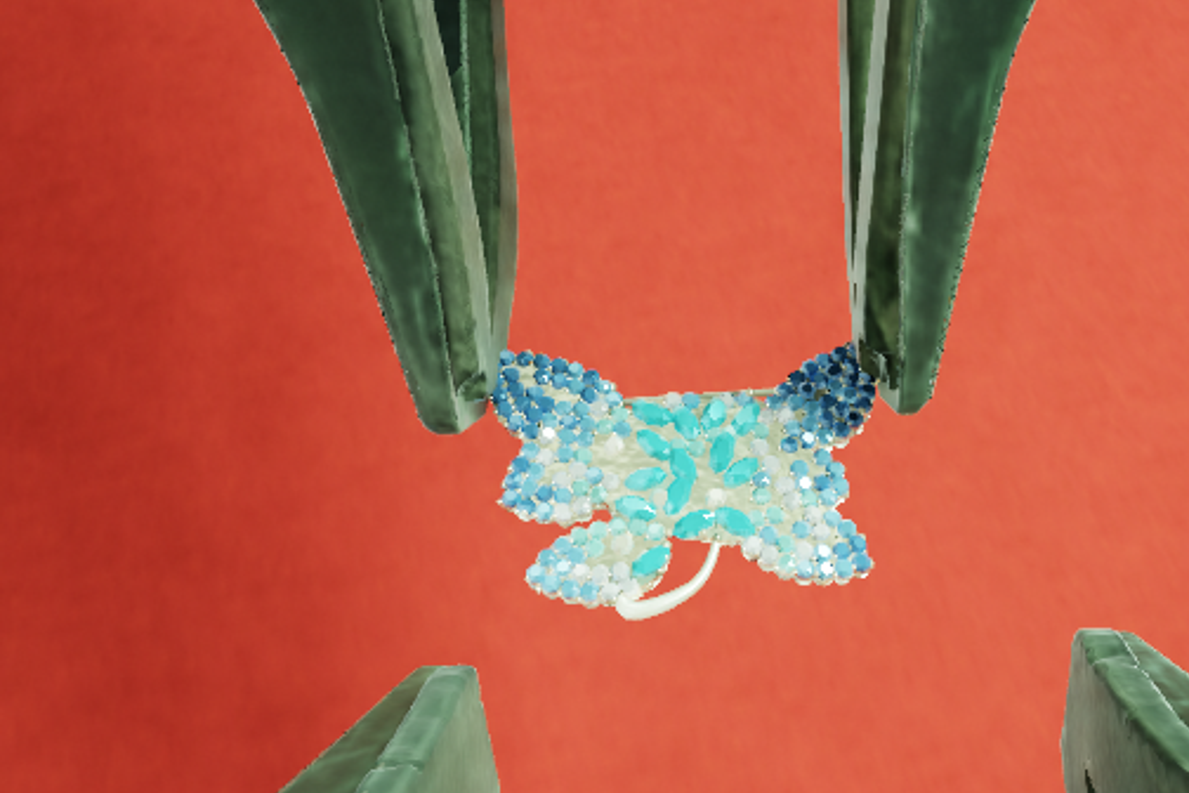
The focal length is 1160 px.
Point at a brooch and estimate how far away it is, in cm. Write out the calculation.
Location: (758, 499)
Endpoints: (503, 486), (846, 479)
Apparent size = sqrt((846 - 503)**2 + (486 - 479)**2) = 343 px
Actual size ~ 3.4 cm
Depth = focal length * actual size / apparent size = 1160 * 3.4 / 343 = 11.5 cm
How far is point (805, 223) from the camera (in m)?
0.298
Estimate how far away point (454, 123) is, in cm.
10.1
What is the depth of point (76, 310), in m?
0.279
